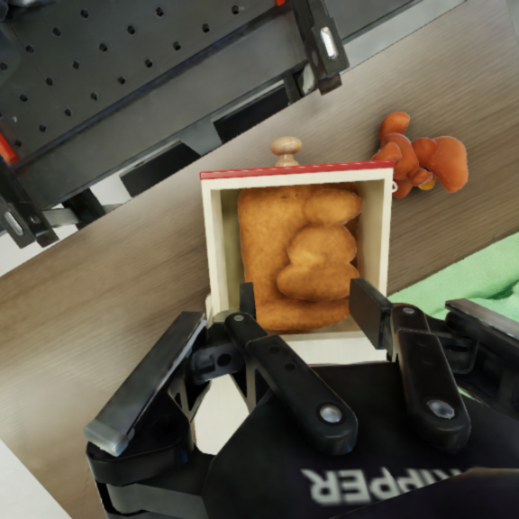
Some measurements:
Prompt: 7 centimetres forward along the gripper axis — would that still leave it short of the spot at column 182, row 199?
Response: yes

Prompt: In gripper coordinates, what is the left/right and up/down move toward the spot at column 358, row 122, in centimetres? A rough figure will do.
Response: The gripper should go 7 centimetres right and 10 centimetres up.

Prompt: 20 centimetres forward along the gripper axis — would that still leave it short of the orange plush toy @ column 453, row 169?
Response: no

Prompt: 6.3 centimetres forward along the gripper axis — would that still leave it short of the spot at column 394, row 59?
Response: yes

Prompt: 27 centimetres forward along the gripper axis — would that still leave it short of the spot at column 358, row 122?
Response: no

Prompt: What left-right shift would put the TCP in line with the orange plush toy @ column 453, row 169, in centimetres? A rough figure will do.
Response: Best guess: 13 centimetres right.

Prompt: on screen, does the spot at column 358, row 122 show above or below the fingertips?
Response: The spot at column 358, row 122 appears above the fingertips in the image.

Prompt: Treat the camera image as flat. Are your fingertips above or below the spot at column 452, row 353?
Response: In the camera image, the fingertips are above the spot at column 452, row 353.

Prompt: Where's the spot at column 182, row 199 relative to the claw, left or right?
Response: Pretty sure it's left.

